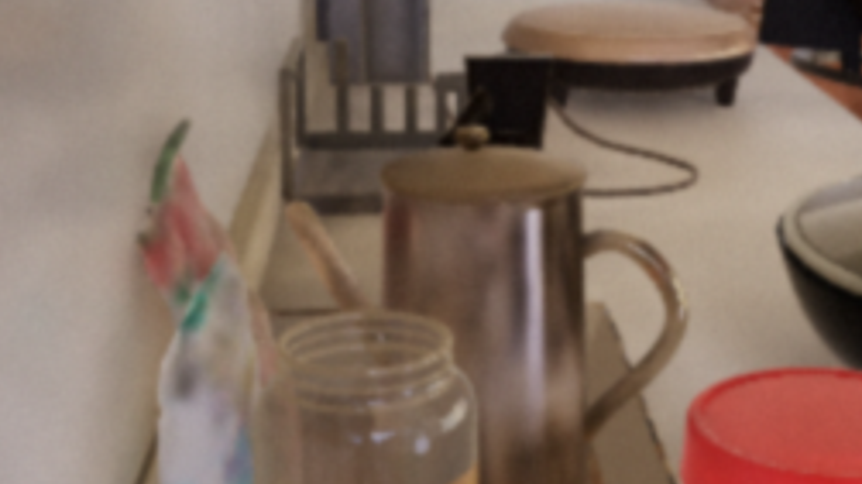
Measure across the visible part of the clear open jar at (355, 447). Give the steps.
Actual size ~ 9.5 cm
Opposite edges: (254, 447), (476, 447)
Apparent size = 476 - 254 = 222 px
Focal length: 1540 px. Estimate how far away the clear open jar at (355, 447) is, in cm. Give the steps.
Distance = focal length * actual size / apparent size = 1540 * 9.5 / 222 = 65.9 cm
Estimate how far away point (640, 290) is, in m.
1.193
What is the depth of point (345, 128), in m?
1.560
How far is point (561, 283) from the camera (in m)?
0.764
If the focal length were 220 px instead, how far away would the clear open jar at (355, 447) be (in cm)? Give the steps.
Distance = focal length * actual size / apparent size = 220 * 9.5 / 222 = 9.4 cm
